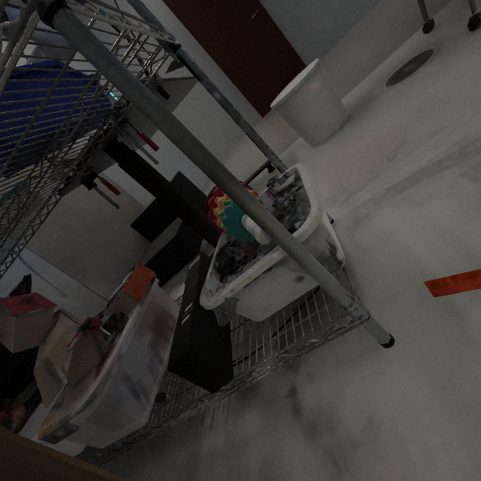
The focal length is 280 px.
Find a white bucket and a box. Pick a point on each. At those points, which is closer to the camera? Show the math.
White bucket: pixel (309, 97), depth ~ 143.6 cm
Box: pixel (18, 331), depth ~ 66.9 cm
Comparison: 66.9 < 143.6
Answer: box
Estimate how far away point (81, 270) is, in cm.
177.6
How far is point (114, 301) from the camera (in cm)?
83.4
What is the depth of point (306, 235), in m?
0.481
